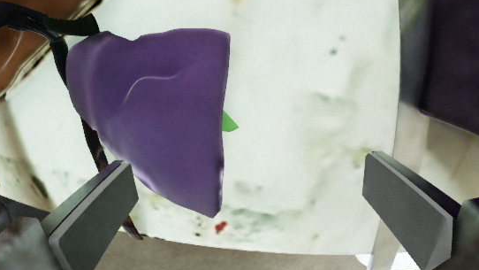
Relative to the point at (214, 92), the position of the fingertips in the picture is lower.
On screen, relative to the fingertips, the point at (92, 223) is lower.
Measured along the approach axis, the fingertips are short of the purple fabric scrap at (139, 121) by 2 inches.
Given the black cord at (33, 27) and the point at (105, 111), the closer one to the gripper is the point at (105, 111).
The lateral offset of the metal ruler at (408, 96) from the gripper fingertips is 5 inches right.
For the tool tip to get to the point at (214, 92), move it 1 inch left, 1 inch up and 3 inches forward.
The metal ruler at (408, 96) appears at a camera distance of 6 inches.
